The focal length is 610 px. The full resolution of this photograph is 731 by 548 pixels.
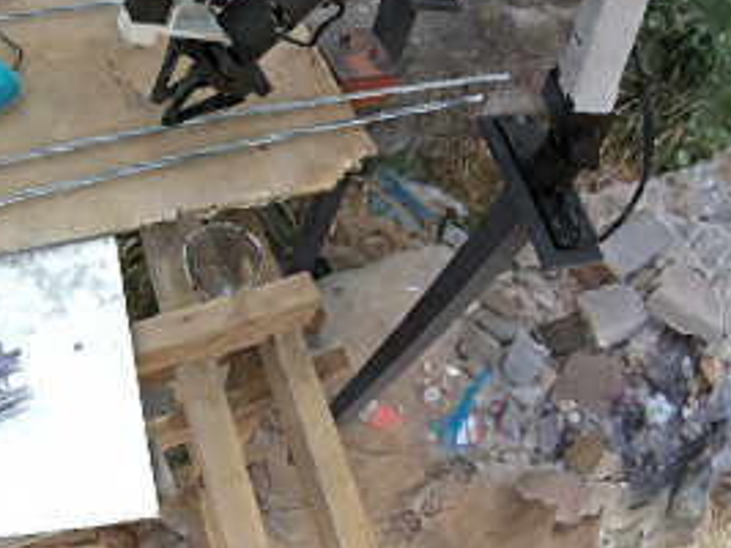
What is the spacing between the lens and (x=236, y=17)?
1.551ft

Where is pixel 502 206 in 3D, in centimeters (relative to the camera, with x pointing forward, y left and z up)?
(79.3, -18.4, 8.5)

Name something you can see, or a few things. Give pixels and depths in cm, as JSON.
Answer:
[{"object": "white board", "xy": [61, 442], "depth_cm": 43.8}]

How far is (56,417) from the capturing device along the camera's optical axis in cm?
44.7

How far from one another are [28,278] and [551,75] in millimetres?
588

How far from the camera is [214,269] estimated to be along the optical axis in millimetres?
688

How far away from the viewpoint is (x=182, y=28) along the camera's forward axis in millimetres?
444

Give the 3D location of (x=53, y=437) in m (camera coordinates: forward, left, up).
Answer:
(0.438, 0.249, -0.139)

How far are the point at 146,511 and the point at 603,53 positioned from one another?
0.582 m

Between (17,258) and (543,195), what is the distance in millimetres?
596

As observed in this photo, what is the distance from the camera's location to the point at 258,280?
62.0cm

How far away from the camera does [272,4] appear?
0.467 meters

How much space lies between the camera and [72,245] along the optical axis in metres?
0.536

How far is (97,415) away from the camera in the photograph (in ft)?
1.509
